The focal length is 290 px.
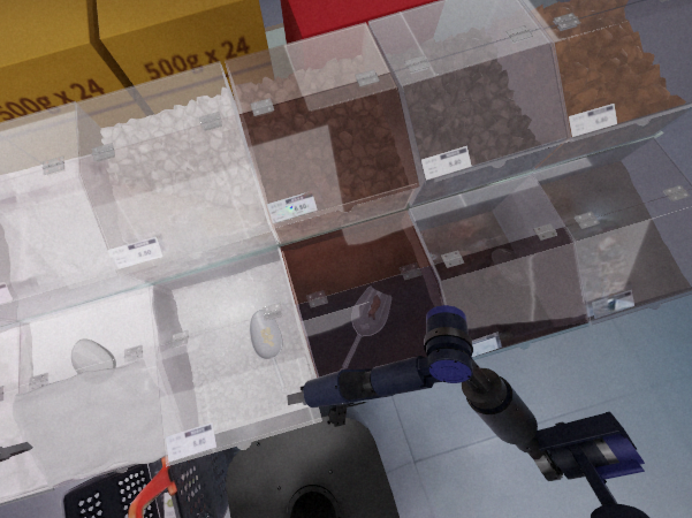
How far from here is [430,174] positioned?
0.661 metres

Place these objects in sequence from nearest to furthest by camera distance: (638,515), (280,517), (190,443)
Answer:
(638,515) → (190,443) → (280,517)

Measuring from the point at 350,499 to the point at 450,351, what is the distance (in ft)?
3.113

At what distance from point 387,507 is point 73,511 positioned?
109.1 cm

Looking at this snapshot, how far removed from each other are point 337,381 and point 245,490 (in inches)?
36.37

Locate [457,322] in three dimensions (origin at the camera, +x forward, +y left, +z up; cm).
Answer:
(45.5, -15.9, -9.9)

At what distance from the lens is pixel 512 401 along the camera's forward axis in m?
0.478

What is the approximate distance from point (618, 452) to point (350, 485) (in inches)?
32.59

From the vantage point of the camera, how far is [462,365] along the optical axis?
16.00 inches

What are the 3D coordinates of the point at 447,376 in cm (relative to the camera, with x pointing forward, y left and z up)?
(42.9, -13.7, -17.1)

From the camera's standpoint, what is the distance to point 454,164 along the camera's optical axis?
2.197 feet

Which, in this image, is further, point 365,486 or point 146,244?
point 365,486

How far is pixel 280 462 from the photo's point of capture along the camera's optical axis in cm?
102.3

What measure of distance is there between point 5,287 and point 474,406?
94.1 centimetres

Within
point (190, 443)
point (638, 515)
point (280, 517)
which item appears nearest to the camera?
point (638, 515)

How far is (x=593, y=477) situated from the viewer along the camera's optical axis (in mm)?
496

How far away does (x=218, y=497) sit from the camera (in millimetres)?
1047

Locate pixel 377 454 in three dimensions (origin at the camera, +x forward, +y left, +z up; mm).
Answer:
(1060, -100, -722)

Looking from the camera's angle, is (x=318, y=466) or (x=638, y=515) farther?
(x=318, y=466)

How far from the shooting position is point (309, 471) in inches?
40.23

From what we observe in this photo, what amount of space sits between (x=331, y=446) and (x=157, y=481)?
1.891 ft

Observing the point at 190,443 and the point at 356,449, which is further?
the point at 356,449

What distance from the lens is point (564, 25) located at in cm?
70.4
